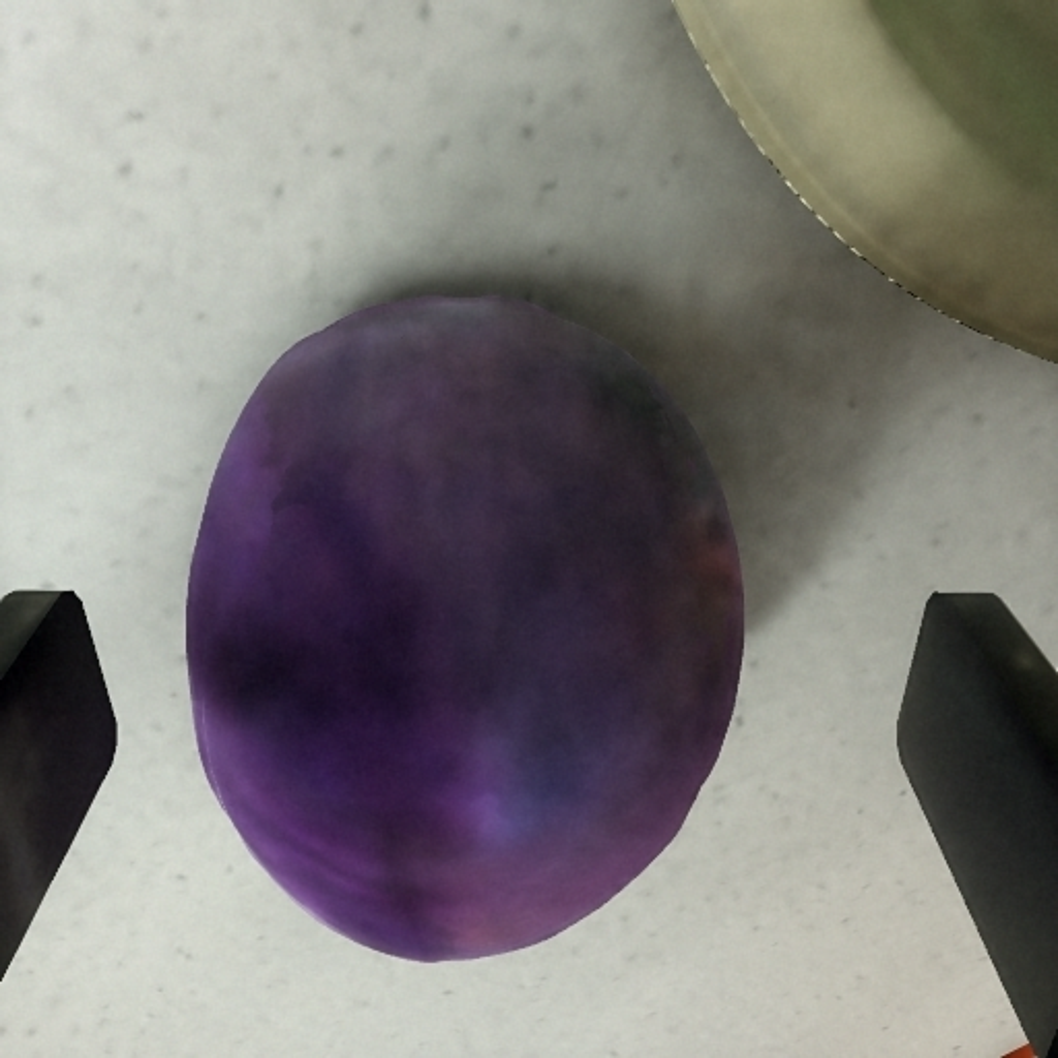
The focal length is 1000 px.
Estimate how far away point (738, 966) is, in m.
0.22
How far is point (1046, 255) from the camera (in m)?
0.10
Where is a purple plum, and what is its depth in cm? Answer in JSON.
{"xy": [561, 703], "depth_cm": 9.7}
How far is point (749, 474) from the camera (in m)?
0.15
